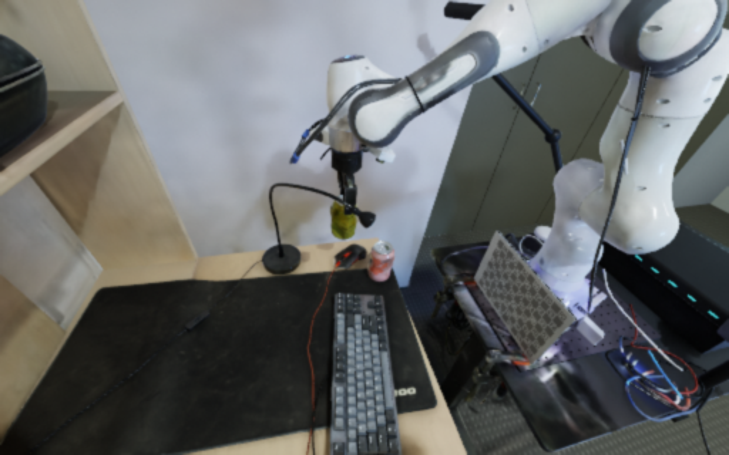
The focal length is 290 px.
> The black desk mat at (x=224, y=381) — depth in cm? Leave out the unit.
61.6
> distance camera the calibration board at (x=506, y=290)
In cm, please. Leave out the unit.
75.8
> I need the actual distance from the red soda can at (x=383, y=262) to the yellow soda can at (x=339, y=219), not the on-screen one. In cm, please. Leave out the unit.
16.9
